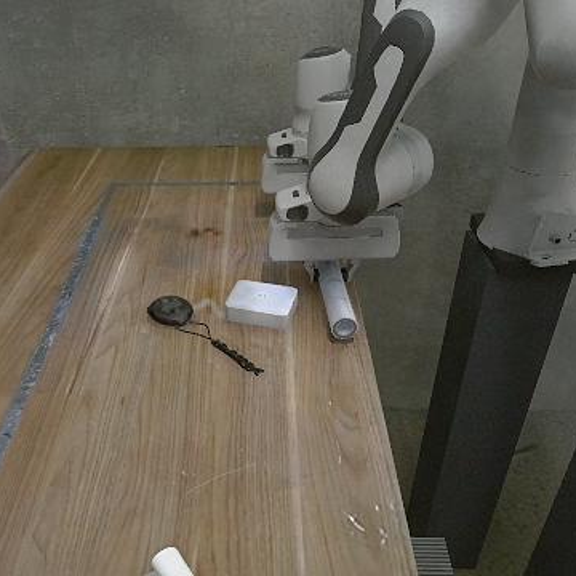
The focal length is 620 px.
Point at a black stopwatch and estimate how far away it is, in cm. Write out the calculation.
Position in the image: (178, 306)
Edge pixels: (147, 310), (193, 310)
Size in pixels = 193 − 147 = 46 px
True size ≈ 6.9 cm
Depth = focal length × true size / size in pixels = 620 × 6.9 / 46 = 93.0 cm
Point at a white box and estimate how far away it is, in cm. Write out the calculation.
Position in the image: (242, 300)
Edge pixels: (227, 299), (295, 309)
Size in pixels = √((295 − 227)² + (309 − 299)²) = 69 px
True size ≈ 10.4 cm
Depth = focal length × true size / size in pixels = 620 × 10.4 / 69 = 93.4 cm
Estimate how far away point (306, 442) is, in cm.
73.9
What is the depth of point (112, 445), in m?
0.744
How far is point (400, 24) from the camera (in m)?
0.639
